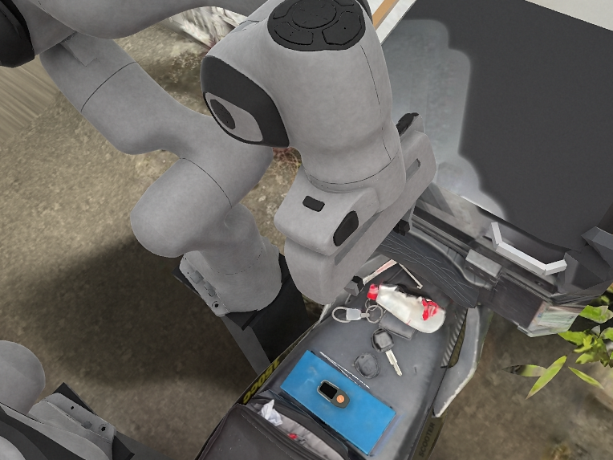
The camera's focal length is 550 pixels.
[INFO] the white bottle seen at [418, 307] depth from viewpoint: 95.3 centimetres
[INFO] the point at [308, 150] camera depth: 45.3 centimetres
[INFO] the key seen at [380, 335] vs the point at [491, 260] farther: the key seen at [380, 335]
[INFO] true distance the key seen at [380, 335] to the point at [599, 281]: 43.7 centimetres
[INFO] depth reading for the point at [202, 239]: 81.4 centimetres
[INFO] depth order the point at [269, 152] vs the point at [286, 50] - farther: the point at [269, 152]
[INFO] 3D dist the white bottle seen at [418, 307] to the point at [586, 230]: 39.5 centimetres
